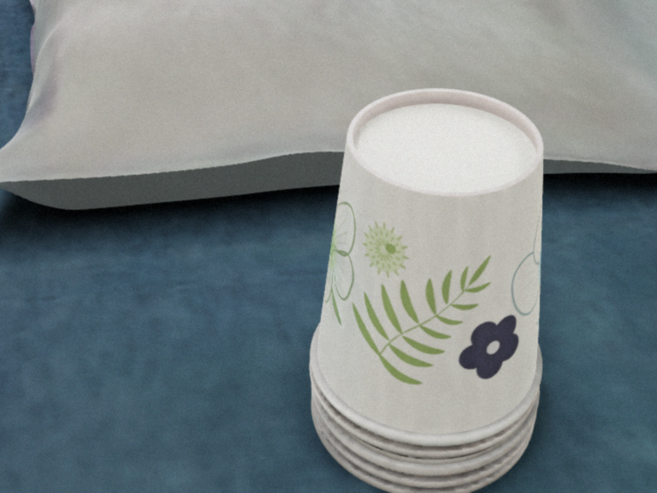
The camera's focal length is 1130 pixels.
1. depth from camera for the spot at pixel (496, 353)
In cm, please. Digits only.
31.3
2. How far does the camera sit from the stacked white paper cups near (417, 195) in cm? Digits only.
28.3
3. Can you tell how much farther the camera is from the spot at pixel (84, 25) than from the spot at pixel (452, 251) in cm? Digits only.
17.0
4. Please tell me the depth of the spot at pixel (386, 261) as seen from the camera. In cm, please. Digits only.
29.8
5. So which is further, the spot at pixel (540, 249) or the spot at pixel (59, 330)?
spot at pixel (59, 330)
6. Find the distance between the spot at pixel (292, 466) and the camera. In cm, please. Digits only.
34.5
7. How far does the spot at pixel (59, 330) sit from the stacked white paper cups near (417, 195) in cm? Digits only.
16.4
8. How much distance lies between the spot at pixel (540, 249) and the spot at pixel (386, 261), point to point in cm? Digits only.
4.7
